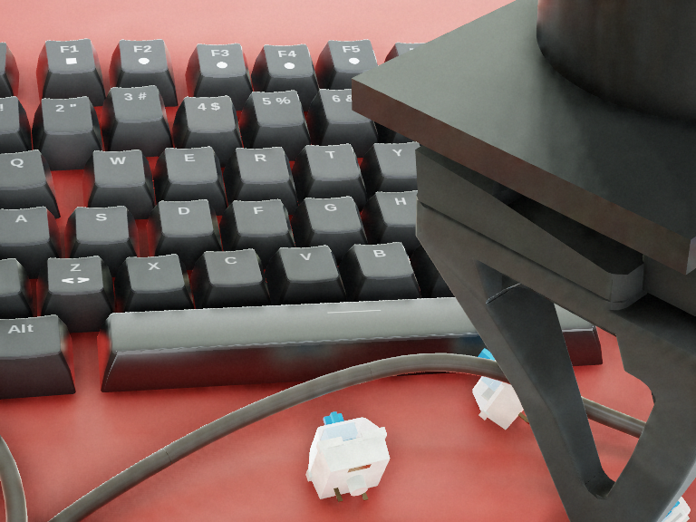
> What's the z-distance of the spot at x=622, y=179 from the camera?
221 mm
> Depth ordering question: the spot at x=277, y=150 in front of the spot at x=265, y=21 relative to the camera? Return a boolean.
true
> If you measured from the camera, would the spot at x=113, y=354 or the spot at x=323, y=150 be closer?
the spot at x=113, y=354
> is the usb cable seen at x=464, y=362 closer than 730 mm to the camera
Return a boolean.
true
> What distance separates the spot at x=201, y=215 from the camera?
381 mm
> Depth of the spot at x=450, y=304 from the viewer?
366 mm
